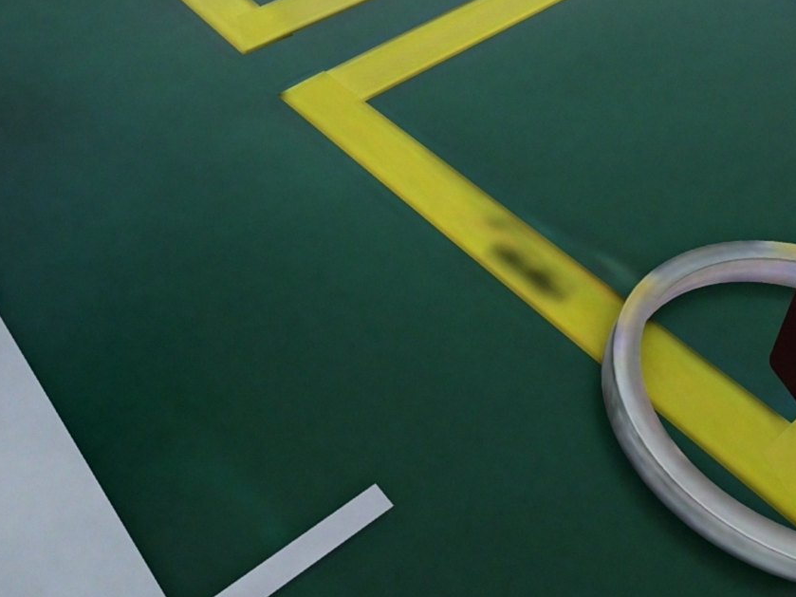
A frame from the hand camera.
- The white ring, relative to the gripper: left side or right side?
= right
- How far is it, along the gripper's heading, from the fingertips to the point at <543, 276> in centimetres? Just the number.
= 11.9
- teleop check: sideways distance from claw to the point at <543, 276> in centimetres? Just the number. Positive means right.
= +5.4
